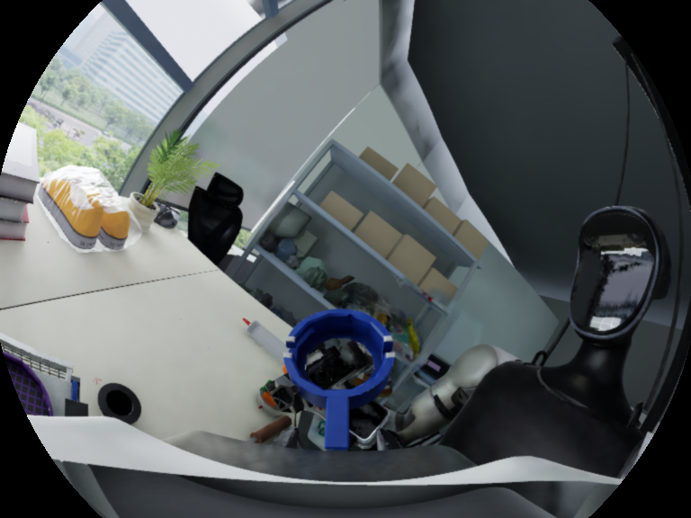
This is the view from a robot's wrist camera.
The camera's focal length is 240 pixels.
### Straight-line distance, the clear syringe @ column 254, row 328 to the black container @ column 120, row 407? I need it in cm.
36.4cm

### Need the closer of the fork @ column 259, row 436 and the blue collar @ column 370, row 329 to the camera.
The blue collar

### How far does the blue collar @ column 370, row 329 sit from the fork @ column 259, row 436? I need it in cm.
24.7cm

### Farther one, the black container @ column 120, row 407 or the orange shoes @ column 103, row 223?
The orange shoes

